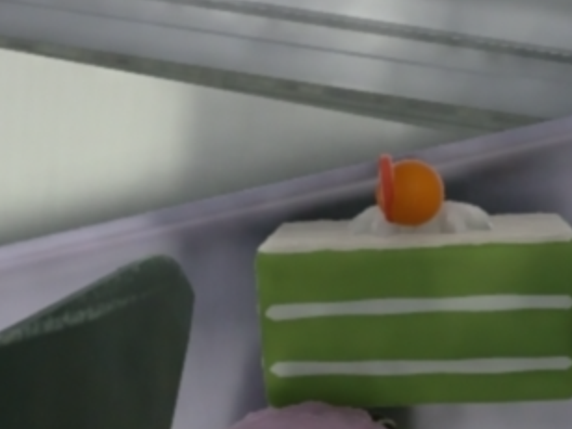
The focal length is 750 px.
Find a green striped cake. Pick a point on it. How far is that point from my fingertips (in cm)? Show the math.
Where the fingertips would meet: at (395, 245), depth ≈ 14.4 cm
Green striped cake: at (457, 331), depth ≈ 14.9 cm
Ahead = object depth - fingertip depth = 14.9 - 14.4 = 0.5 cm
Right of the fingertips ≈ 1.2 cm
Down from the fingertips ≈ 1.7 cm
Distance = √(ahead² + right² + down²) = √(0.5² + 1.2² + 1.7²) = 2.1 cm
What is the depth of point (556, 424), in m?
0.183
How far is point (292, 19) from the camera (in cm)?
22.1
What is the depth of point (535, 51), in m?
0.220
